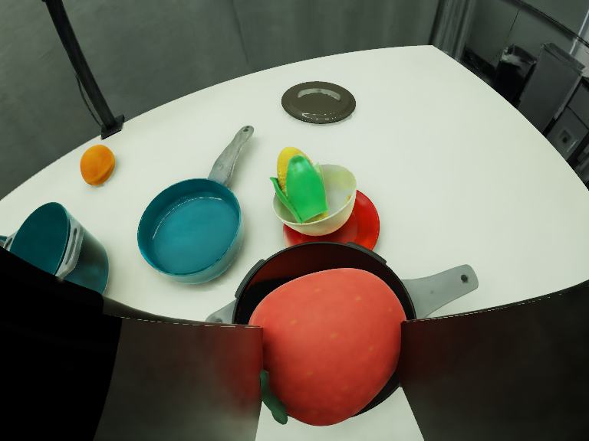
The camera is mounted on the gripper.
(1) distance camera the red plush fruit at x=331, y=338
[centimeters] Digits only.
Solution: 6.0
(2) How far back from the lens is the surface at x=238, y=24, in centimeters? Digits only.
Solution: 77.3
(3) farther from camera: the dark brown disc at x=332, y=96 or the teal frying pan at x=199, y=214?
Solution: dark brown disc
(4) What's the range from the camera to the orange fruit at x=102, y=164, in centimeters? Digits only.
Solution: 31.3
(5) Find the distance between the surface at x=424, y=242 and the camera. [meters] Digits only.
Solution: 0.266
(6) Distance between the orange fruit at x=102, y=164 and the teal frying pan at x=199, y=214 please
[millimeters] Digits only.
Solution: 182
